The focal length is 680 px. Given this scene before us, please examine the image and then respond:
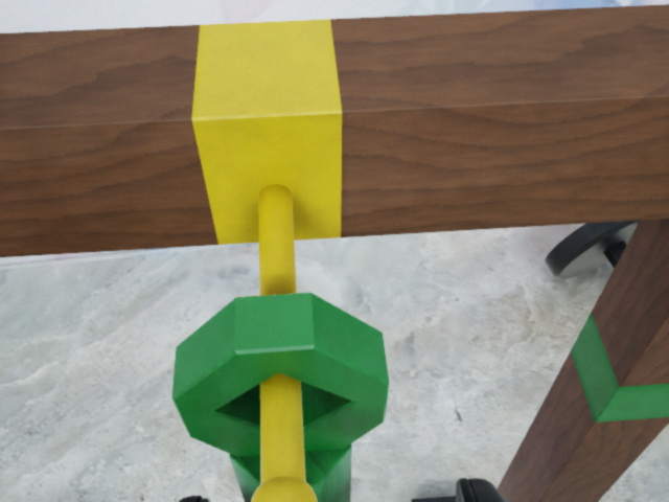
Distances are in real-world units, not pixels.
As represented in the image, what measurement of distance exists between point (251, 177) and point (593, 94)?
4.4 cm

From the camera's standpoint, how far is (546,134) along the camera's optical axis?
8.7cm

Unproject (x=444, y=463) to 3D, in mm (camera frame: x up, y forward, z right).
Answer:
(-128, 406, 66)

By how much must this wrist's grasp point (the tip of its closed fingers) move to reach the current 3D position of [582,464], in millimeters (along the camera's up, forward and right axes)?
(-18, 85, 67)

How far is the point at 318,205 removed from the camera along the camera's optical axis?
0.094m

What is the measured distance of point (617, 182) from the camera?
3.74 inches

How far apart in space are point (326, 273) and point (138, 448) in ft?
0.575

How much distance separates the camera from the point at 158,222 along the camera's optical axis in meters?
0.094

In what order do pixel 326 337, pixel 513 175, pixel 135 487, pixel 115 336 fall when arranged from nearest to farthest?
1. pixel 326 337
2. pixel 513 175
3. pixel 135 487
4. pixel 115 336

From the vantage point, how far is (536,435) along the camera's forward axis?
0.666 feet

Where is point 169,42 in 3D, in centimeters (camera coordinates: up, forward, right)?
(2.8, 9.0, -2.2)

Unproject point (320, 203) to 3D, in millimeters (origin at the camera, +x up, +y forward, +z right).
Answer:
(7, 94, -2)

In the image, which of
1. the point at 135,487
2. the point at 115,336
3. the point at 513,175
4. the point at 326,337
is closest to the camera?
the point at 326,337

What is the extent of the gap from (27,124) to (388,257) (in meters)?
0.433

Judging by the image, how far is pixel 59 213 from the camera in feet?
0.300

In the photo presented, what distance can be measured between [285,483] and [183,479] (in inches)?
14.36

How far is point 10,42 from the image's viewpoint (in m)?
0.090

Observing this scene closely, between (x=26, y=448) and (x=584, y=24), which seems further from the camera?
(x=26, y=448)

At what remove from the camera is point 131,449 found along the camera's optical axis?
1.352 feet

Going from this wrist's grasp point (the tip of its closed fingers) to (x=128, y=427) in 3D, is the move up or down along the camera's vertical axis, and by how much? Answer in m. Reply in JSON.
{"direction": "down", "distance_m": 0.070}

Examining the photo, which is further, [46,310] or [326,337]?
[46,310]

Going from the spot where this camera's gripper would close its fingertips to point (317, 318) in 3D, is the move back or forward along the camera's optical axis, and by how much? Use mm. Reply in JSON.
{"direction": "back", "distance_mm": 27}

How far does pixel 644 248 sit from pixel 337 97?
3.15 inches

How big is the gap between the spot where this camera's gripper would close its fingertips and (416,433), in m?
0.333

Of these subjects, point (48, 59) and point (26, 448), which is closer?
point (48, 59)

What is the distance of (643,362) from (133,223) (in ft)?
0.345

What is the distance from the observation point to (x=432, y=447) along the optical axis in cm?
41.3
